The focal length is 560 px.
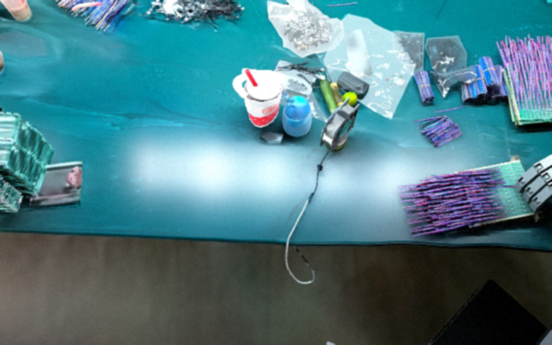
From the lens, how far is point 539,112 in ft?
5.453

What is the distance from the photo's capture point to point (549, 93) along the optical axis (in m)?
1.679

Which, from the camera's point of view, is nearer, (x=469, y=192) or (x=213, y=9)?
(x=469, y=192)

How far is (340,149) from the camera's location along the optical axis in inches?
64.73

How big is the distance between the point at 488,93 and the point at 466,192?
360mm

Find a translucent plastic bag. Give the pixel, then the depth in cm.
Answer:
[373, 45], 178.8 cm

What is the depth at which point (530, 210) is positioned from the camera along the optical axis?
1542mm

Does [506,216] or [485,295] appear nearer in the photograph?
[506,216]

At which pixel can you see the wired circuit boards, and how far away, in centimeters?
(533, 103), 167.3 centimeters

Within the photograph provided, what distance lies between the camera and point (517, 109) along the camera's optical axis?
1664mm

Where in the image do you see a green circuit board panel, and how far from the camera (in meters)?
[510, 201], 1.554 meters

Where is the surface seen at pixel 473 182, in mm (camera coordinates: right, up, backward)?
(552, -28, -1568)

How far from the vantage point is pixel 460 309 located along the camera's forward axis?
6.169 ft

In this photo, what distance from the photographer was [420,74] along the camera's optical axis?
172.9 cm

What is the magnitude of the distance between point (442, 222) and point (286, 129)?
510mm

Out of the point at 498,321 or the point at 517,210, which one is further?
the point at 498,321

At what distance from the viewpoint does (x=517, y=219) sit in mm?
1565

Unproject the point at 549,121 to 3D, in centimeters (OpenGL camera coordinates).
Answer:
(81.2, 15.2, -166.1)

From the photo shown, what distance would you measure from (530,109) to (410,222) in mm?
521

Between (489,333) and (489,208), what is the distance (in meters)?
0.471
